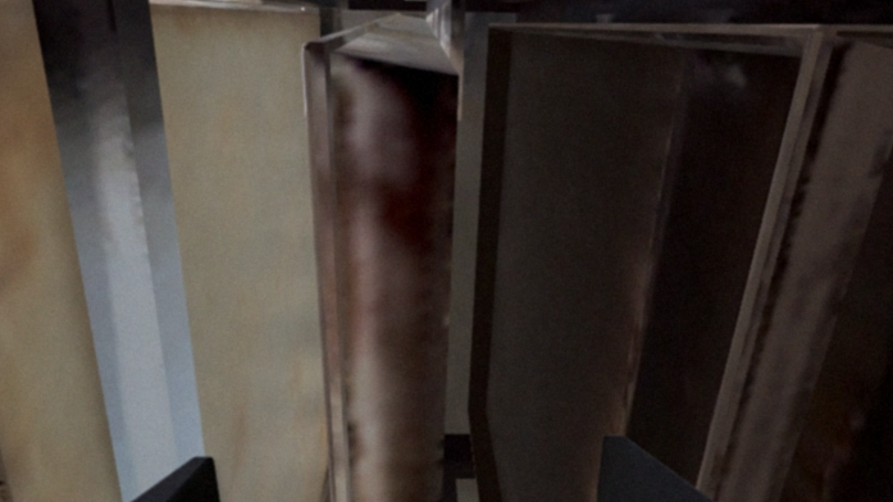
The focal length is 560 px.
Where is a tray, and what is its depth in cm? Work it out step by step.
Pixel: (388, 333)
Edge pixels: (318, 294), (450, 285)
Apparent span = √((450 - 318)² + (294 - 285)²) = 132 px
Actual span ≈ 2.4 cm
Distance = focal length · actual span / apparent span = 560 · 2.4 / 132 = 10.2 cm
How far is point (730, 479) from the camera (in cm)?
13.0
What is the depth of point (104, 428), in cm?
15.9
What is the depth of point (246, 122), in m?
0.289
